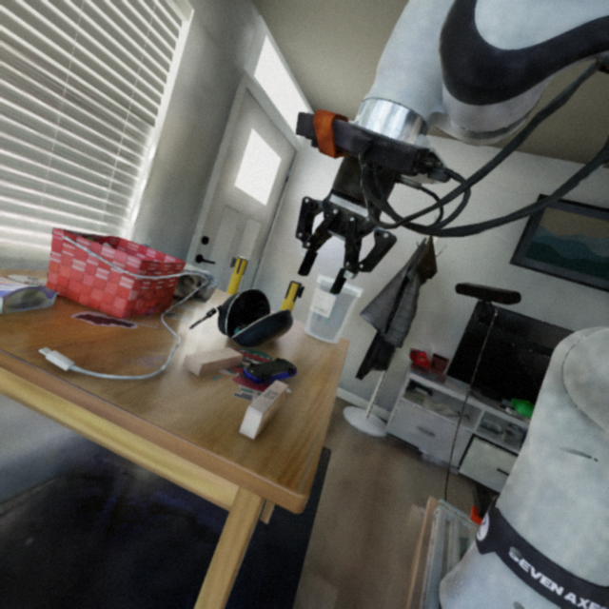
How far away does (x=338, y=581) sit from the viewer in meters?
1.17

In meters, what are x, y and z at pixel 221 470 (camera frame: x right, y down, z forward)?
(-0.061, 0.121, 0.227)

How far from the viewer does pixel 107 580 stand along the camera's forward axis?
0.58 meters

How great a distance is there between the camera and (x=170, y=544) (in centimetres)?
68.9

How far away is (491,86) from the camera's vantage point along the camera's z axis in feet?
0.83

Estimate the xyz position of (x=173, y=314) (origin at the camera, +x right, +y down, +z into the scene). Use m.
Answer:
(-0.215, 0.016, 0.512)

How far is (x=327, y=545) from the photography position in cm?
131.0

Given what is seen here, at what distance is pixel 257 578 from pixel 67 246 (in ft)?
2.50

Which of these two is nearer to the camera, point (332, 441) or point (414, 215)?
point (414, 215)

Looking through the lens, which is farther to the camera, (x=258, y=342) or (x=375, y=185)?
(x=258, y=342)

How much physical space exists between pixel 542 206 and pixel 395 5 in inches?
81.60

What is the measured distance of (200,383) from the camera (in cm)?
32.0

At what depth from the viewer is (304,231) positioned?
1.424 feet

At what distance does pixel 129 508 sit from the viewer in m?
0.74

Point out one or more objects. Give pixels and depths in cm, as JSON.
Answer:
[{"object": "toy car", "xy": [285, 370], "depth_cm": 38.7}, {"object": "white cable", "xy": [51, 356], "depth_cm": 25.4}, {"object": "clear container", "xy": [326, 315], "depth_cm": 68.7}, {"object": "wooden block", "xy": [225, 356], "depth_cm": 37.5}, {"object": "black open case", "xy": [257, 303], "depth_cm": 60.7}]

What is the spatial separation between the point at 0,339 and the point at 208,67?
2.06 meters

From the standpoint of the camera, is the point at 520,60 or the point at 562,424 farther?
the point at 562,424

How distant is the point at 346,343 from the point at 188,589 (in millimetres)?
597
